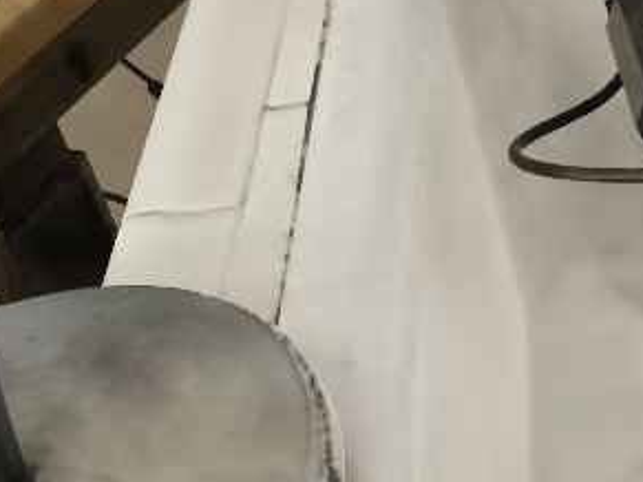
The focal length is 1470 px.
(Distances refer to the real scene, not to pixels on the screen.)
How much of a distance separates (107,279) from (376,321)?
89 millimetres

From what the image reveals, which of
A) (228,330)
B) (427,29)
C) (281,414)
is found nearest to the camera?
(281,414)

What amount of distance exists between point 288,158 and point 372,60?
55 millimetres

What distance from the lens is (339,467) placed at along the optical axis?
1.093 feet

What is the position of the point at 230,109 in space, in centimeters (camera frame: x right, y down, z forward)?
(-3.1, -4.4, 50.3)

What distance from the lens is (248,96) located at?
19.96 inches

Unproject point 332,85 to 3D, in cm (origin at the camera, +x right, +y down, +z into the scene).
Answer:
(0.4, -5.2, 49.7)

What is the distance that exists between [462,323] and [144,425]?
16.5 centimetres

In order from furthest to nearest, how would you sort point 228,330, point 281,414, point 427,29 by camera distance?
point 427,29
point 228,330
point 281,414

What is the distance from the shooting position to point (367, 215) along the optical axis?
1.431 feet

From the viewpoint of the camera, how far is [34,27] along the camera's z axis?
1.011 meters

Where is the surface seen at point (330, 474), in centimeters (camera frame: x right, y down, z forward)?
(0.2, 5.2, 32.7)

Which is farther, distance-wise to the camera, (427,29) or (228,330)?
(427,29)

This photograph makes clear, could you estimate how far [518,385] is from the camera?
1.912 ft

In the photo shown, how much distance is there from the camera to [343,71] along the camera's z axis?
502mm

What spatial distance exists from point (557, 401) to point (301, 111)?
0.667 ft

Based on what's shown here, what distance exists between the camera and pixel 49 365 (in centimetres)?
37.2

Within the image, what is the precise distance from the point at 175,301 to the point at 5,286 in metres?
0.720

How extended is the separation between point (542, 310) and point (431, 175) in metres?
0.200

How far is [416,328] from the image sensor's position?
16.07 inches

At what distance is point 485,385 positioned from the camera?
505mm
